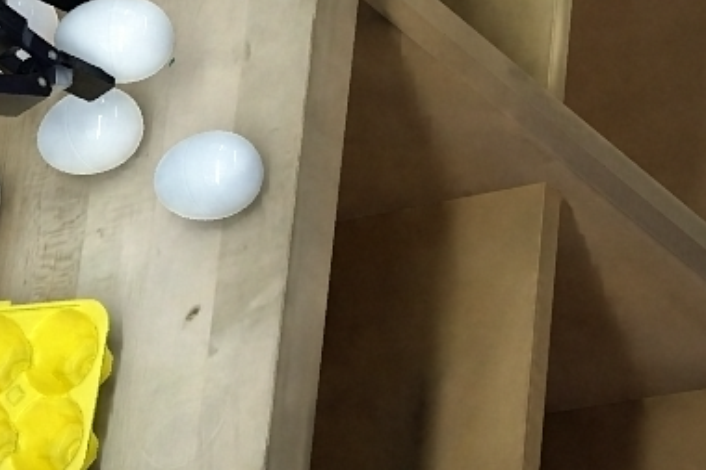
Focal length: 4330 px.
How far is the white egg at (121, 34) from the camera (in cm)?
222.6
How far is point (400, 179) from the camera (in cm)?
258.1
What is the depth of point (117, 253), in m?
2.29
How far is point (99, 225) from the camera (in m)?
2.31
